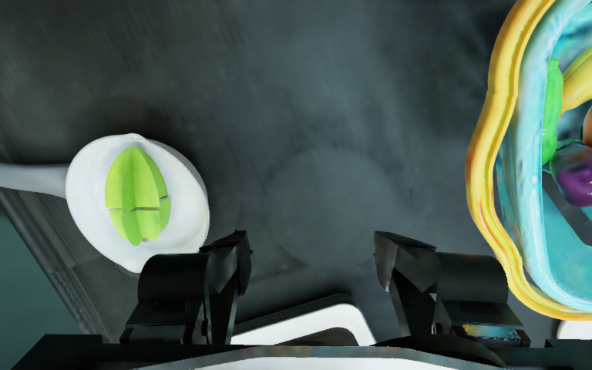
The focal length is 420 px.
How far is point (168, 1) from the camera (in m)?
0.30
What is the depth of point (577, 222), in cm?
34.6
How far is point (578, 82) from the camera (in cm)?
27.7
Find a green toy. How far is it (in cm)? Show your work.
Pixel: (140, 185)
Endpoints: (126, 148), (138, 207)
Apparent span = sqrt((138 - 126)**2 + (207 - 148)**2) = 60 px
Real span ~ 4.6 cm
Depth = focal length * real span / apparent span = 420 * 4.6 / 60 = 32.2 cm
